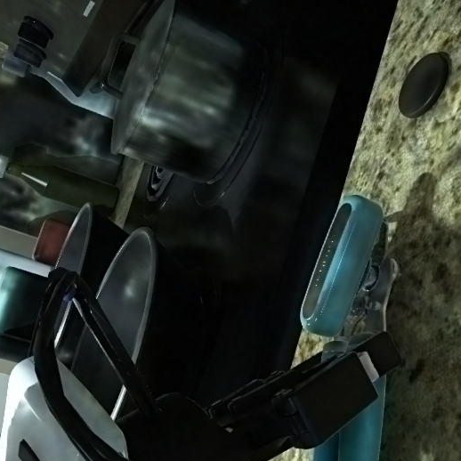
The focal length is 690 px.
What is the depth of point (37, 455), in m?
0.28
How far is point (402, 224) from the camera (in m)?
0.46
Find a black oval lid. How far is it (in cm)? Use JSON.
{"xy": [434, 73], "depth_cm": 47.5}
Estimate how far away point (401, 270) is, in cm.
44.7
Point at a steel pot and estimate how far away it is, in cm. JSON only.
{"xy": [186, 95], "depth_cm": 73.9}
